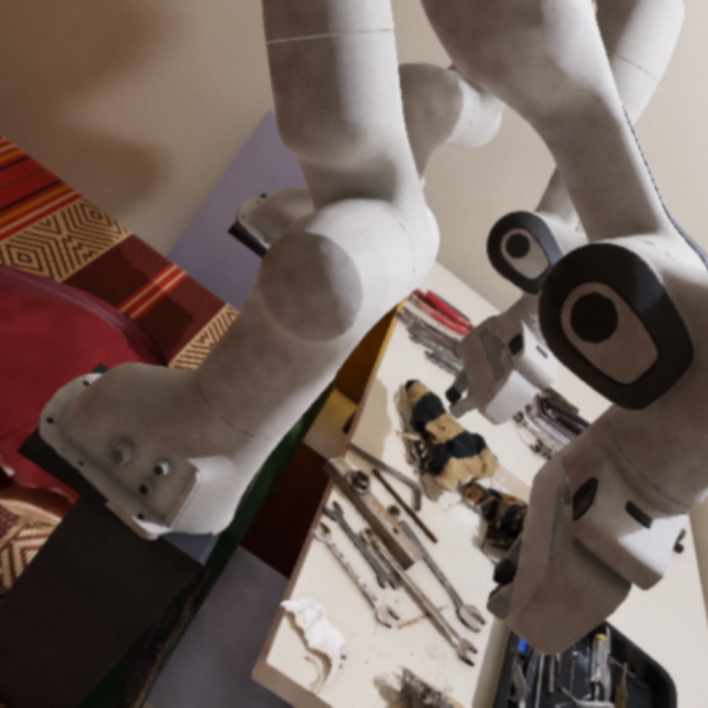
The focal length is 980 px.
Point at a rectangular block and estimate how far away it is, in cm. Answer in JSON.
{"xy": [387, 524], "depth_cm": 120.8}
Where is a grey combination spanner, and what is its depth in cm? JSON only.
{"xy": [463, 608], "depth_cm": 120.4}
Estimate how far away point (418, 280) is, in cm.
91.5
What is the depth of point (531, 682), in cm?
116.4
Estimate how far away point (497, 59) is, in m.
0.651
